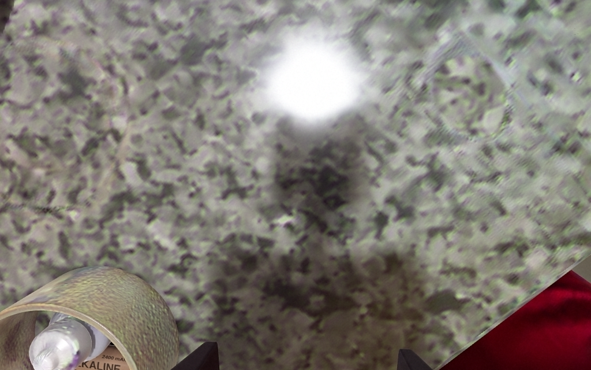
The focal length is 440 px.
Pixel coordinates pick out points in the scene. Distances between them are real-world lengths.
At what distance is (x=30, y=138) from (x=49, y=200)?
33 mm

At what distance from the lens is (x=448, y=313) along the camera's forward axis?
0.23 meters

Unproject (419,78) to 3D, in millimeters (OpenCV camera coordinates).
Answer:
(59, -51, 212)

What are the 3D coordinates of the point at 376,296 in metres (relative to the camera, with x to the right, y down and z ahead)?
(0.041, 0.057, 0.228)

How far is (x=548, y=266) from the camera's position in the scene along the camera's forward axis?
22.2cm

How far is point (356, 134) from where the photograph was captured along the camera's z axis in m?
0.22

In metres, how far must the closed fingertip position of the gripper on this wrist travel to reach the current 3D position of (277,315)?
0.12

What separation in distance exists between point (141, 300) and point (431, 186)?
153mm

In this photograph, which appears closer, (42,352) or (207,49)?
(42,352)

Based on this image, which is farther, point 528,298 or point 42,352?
point 528,298

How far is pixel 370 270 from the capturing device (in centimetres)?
22.6

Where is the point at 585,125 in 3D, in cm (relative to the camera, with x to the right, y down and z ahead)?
(13.8, -2.8, 21.1)

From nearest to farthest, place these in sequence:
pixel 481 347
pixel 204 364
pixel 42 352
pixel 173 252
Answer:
pixel 204 364
pixel 42 352
pixel 173 252
pixel 481 347

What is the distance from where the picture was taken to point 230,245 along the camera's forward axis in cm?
22.8

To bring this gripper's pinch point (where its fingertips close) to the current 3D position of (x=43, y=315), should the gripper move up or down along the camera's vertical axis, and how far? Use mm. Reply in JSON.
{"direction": "down", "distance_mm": 25}

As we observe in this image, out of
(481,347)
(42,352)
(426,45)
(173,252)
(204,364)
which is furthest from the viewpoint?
(481,347)

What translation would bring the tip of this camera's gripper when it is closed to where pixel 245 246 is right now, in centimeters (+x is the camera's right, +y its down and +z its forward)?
(-2.8, -1.3, 11.7)

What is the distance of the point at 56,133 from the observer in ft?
0.74

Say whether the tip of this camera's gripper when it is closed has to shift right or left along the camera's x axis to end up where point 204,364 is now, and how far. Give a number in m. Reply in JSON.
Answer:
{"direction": "left", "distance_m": 0.023}

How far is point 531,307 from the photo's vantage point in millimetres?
325

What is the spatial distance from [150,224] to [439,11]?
0.574 feet

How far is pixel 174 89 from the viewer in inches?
8.60

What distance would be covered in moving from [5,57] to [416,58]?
0.661 ft

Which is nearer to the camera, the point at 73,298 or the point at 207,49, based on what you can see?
the point at 73,298

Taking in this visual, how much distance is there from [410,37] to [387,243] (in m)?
0.10

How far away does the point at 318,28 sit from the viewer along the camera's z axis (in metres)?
0.21

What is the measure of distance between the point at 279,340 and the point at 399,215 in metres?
0.09
